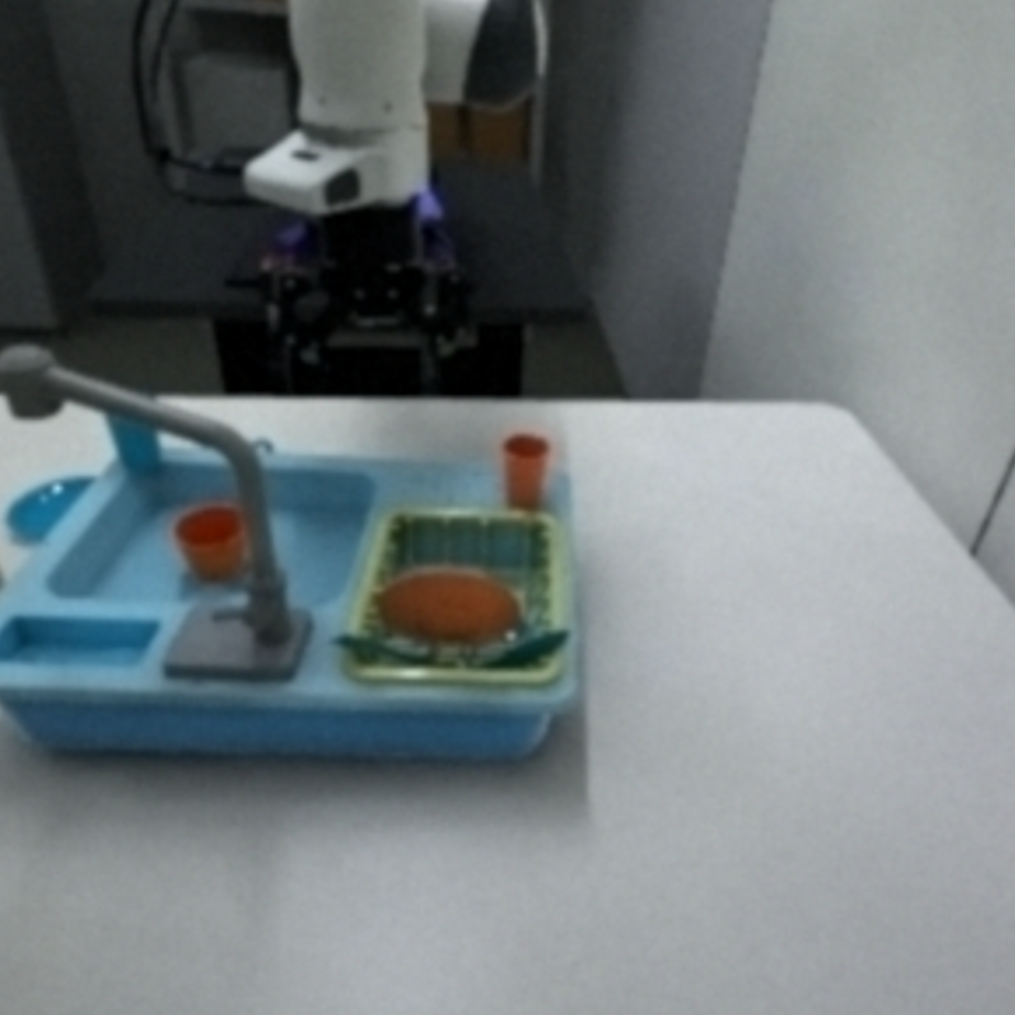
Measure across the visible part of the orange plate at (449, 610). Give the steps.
Real size ≈ 9.5 cm
Edge pixels: (378, 609), (521, 609)
Apparent size = 521 − 378 = 143 px
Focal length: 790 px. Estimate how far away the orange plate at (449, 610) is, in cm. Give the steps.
Depth = focal length × real size ÷ apparent size = 790 × 9.5 ÷ 143 = 52.5 cm
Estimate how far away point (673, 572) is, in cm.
76.0
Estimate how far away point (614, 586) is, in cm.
73.5
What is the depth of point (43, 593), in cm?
54.6
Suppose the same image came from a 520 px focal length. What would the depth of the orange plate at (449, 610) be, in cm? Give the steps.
Depth = focal length × real size ÷ apparent size = 520 × 9.5 ÷ 143 = 34.5 cm
